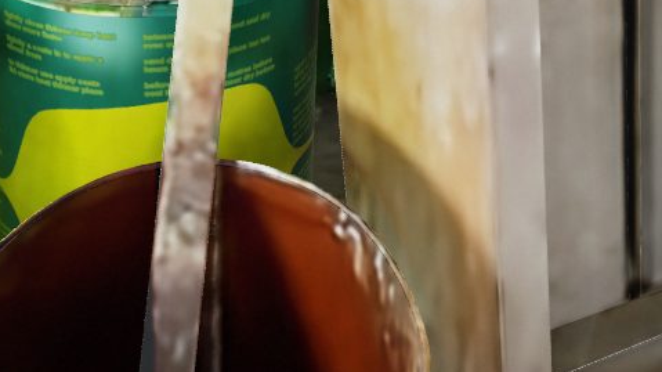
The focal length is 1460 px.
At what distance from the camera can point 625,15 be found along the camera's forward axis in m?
0.62

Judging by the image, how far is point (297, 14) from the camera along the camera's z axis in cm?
65.8

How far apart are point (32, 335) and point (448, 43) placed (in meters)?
0.17

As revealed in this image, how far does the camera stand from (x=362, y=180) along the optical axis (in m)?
0.59

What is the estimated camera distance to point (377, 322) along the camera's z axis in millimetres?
475

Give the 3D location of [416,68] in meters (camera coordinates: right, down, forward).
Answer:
(0.031, -0.043, 0.534)

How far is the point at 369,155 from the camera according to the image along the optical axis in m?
0.58

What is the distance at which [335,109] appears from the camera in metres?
0.94

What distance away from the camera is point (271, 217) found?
1.638 ft

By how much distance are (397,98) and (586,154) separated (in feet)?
0.41

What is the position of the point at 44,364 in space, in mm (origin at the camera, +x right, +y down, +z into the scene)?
(-96, 60, 495)

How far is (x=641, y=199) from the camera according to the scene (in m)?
0.66
